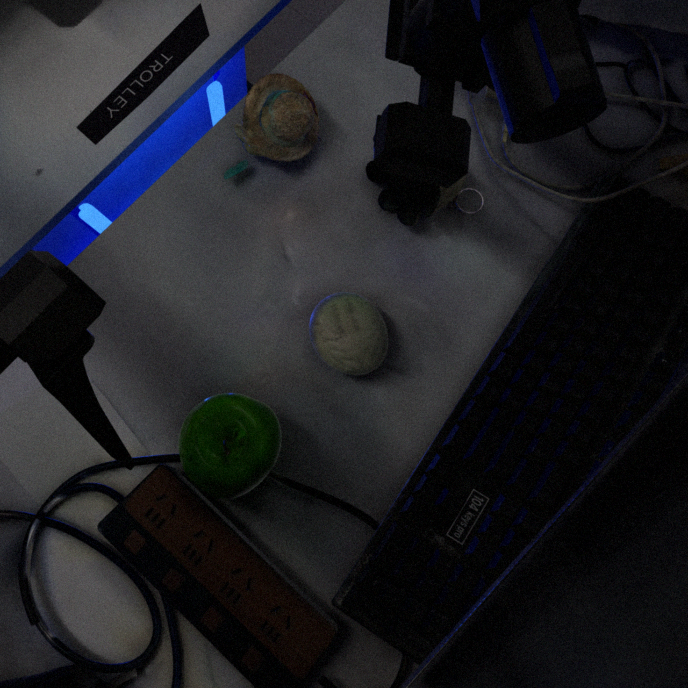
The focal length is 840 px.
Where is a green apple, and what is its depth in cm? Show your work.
Location: (233, 445)
Edges: (208, 494), (248, 396)
Size in the image = sqrt((248 - 208)^2 + (494 - 396)^2) = 106 px
True size: about 7.9 cm
Distance = focal length * true size / size in the image = 840 * 7.9 / 106 = 62.6 cm
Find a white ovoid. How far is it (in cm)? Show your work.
Location: (338, 330)
Edges: (329, 295), (368, 372)
Size in the image = sqrt((368 - 329)^2 + (372 - 295)^2) = 86 px
True size: about 7.1 cm
Distance = focal length * true size / size in the image = 840 * 7.1 / 86 = 69.3 cm
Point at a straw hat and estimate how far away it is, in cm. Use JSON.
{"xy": [277, 114], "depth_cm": 70.6}
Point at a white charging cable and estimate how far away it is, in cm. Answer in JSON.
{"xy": [531, 178], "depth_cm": 74.8}
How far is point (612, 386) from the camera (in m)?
0.66
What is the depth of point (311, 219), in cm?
74.5
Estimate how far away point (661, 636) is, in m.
0.26
